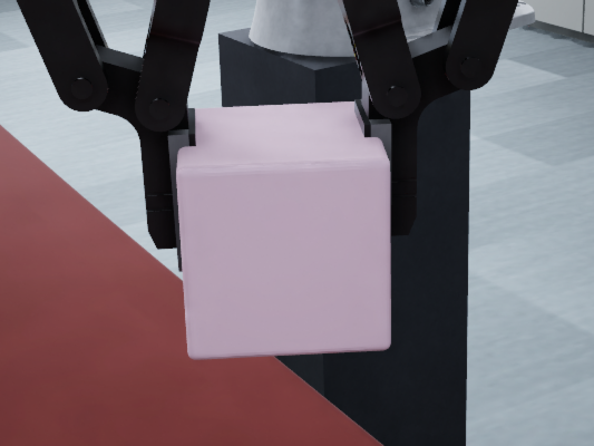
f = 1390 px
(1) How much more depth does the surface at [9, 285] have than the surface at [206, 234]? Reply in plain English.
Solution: It's 12.3 inches farther away.
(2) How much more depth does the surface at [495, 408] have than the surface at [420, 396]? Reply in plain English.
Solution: It's 36.0 inches farther away.
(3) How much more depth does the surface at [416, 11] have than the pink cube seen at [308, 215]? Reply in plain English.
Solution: It's 27.1 inches farther away.
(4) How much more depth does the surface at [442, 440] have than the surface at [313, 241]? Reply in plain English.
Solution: It's 32.6 inches farther away.
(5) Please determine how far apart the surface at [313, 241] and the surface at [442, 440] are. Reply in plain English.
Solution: Close to 33.6 inches.
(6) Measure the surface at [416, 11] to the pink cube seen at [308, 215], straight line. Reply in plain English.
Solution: Close to 28.0 inches.
